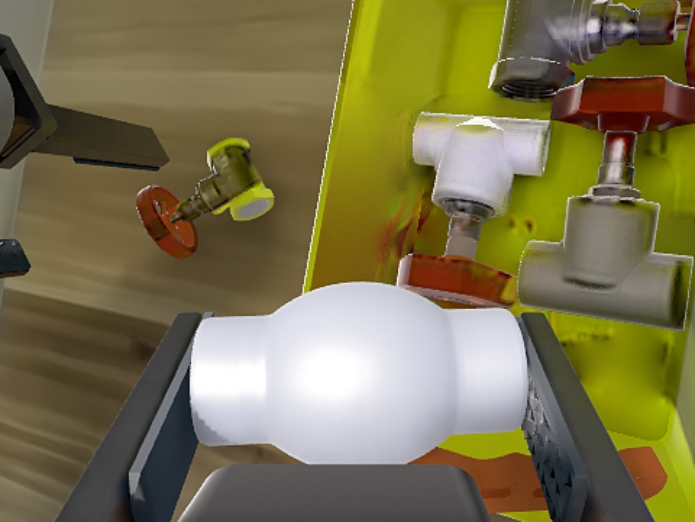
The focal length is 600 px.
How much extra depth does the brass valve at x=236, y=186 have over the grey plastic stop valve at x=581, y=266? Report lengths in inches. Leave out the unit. 4.0
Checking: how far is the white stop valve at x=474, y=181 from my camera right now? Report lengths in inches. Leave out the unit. 11.0
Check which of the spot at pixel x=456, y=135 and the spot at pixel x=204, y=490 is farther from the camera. spot at pixel x=456, y=135
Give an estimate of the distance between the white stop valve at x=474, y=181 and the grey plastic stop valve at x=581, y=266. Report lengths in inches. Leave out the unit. 2.4
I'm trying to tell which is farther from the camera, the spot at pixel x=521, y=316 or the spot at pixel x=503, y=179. spot at pixel x=503, y=179
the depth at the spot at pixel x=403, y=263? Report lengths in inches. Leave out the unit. 11.4
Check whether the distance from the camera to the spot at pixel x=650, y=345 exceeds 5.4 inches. yes
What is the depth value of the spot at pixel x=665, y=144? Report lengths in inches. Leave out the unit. 11.1
